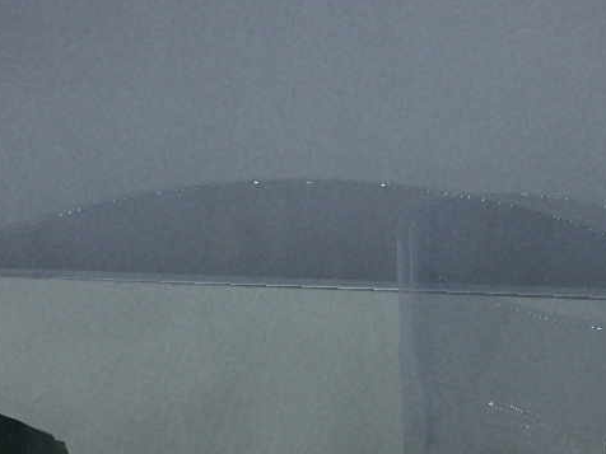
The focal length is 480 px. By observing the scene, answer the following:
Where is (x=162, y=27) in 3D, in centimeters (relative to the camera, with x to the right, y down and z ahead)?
(-7.7, -11.1, 27.0)

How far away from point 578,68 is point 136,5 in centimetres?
24.3

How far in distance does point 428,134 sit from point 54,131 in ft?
0.738

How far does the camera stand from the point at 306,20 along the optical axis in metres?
0.262

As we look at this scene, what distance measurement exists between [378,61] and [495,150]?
8.6 centimetres

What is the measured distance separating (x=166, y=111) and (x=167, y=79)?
1.8cm

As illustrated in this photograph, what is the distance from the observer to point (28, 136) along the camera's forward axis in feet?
0.986

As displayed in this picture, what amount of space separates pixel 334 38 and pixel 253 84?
5.2 cm

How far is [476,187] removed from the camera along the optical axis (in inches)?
11.36

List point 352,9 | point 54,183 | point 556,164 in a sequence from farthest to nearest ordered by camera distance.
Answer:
point 54,183
point 556,164
point 352,9

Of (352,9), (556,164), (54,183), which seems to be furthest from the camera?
(54,183)

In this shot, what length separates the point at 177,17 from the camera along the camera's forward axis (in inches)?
10.50

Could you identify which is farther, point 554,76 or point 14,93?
point 14,93

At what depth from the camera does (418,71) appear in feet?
0.874

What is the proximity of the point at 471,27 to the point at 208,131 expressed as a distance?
0.520 feet

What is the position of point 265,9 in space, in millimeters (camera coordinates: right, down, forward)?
(-20, -117, 261)

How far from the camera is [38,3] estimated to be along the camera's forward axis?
270 millimetres

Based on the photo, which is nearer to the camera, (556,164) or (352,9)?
(352,9)

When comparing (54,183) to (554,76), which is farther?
(54,183)

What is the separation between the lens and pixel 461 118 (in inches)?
10.79

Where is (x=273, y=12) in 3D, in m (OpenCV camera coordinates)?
(-0.016, -0.116, 0.262)

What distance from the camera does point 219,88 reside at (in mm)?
279

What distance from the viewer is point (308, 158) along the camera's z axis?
0.291 metres
